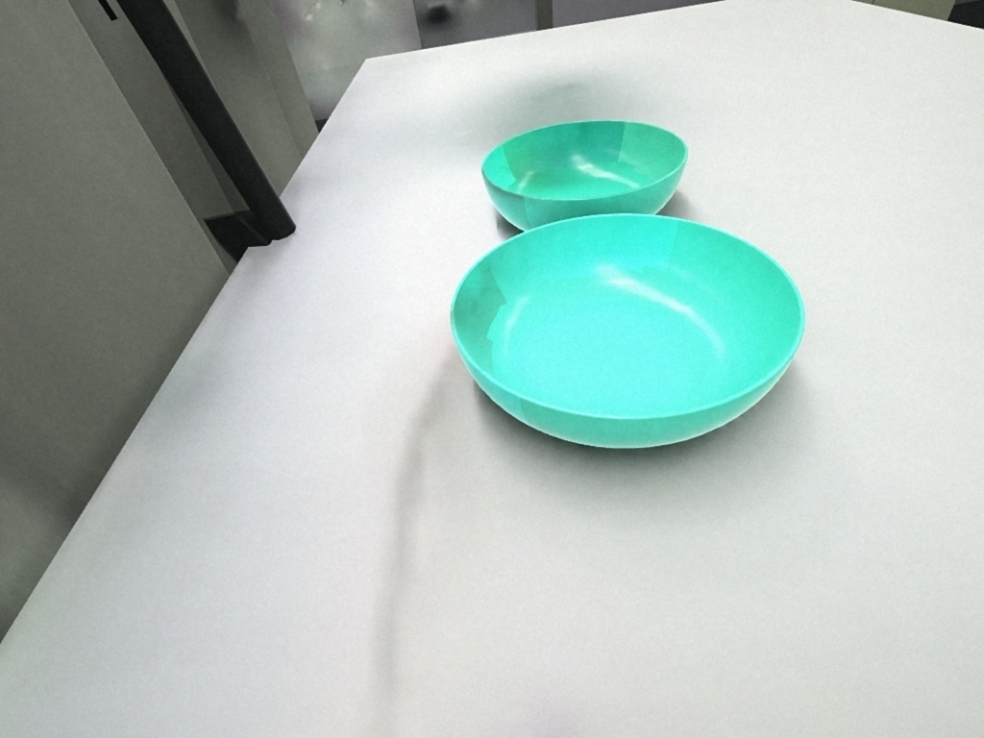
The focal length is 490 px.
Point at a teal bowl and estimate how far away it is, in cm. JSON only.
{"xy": [579, 349], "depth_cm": 25.0}
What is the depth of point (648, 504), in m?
0.187
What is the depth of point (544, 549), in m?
0.180
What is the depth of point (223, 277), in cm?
96.2
